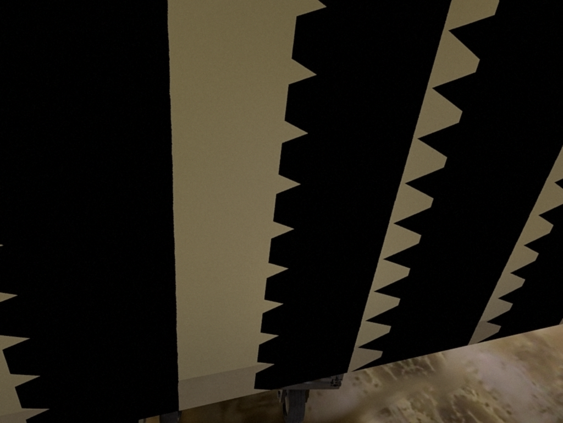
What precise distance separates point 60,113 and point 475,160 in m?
0.17

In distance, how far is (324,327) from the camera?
0.567ft

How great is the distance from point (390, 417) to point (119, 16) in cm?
124.1

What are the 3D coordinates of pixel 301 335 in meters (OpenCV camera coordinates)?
(0.010, 0.065, 0.170)

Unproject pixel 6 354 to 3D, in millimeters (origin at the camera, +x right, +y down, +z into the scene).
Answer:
(-103, 54, 122)

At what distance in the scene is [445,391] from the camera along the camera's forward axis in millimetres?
1143

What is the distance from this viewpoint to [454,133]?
5.68 inches

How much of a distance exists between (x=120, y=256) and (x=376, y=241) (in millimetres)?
112

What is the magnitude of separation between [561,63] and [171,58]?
16.8cm

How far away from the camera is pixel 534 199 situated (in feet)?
0.60

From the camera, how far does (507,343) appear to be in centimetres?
139.4

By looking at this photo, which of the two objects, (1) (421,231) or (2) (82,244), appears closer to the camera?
(2) (82,244)

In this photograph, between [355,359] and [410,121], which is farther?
[355,359]

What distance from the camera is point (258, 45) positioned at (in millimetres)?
120

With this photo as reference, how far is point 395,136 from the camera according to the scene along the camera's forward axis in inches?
5.31

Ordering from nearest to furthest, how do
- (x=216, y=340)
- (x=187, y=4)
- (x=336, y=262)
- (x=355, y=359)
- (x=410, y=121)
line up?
(x=187, y=4) → (x=410, y=121) → (x=336, y=262) → (x=216, y=340) → (x=355, y=359)

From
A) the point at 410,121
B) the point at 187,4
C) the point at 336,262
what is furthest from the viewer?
the point at 336,262

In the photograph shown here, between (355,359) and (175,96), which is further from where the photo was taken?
(355,359)

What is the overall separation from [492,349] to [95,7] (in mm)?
1689

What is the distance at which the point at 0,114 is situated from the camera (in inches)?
3.58

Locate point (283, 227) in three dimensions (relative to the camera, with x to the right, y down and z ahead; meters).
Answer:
(0.001, 0.008, 0.158)

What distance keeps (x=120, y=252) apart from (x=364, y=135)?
0.339 ft

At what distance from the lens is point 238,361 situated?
0.619 ft
